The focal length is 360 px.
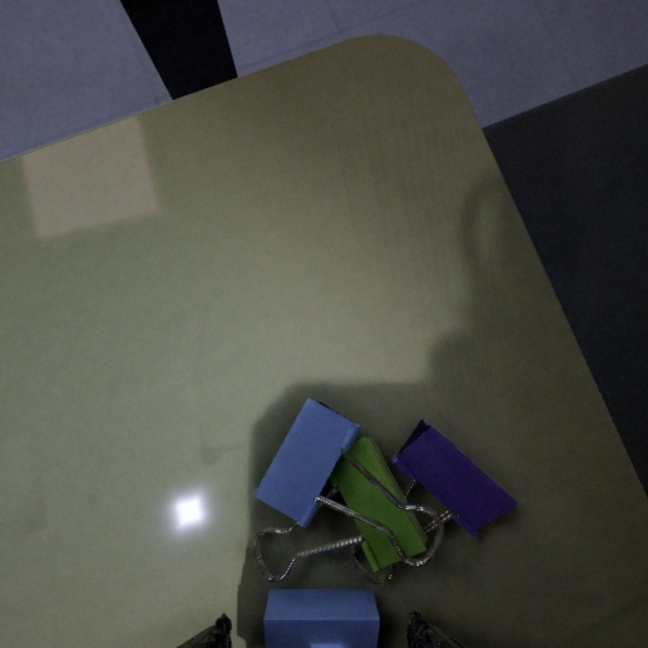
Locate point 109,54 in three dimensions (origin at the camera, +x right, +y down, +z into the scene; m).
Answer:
(-0.553, -0.689, 0.956)

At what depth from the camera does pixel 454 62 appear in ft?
3.189

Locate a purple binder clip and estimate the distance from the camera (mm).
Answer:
(426, 458), 104 mm

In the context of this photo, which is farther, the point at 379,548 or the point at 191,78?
the point at 191,78

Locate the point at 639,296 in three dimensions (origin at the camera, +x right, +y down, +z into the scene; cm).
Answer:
(38.0, -3.0, 43.7)

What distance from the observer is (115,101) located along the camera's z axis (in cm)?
93.7

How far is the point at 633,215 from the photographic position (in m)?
0.452

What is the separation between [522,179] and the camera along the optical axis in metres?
0.456

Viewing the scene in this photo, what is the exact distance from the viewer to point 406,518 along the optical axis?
92 mm

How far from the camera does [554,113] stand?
1.540 feet

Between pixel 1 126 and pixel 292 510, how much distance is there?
1.275 metres

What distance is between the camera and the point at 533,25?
992 mm

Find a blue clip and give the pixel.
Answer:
(322, 622)

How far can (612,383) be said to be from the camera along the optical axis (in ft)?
1.382

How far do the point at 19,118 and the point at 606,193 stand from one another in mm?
1267

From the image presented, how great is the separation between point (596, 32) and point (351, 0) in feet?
2.138

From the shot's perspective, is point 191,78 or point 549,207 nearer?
point 191,78

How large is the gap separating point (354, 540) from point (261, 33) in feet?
3.958

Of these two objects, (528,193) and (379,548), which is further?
(528,193)
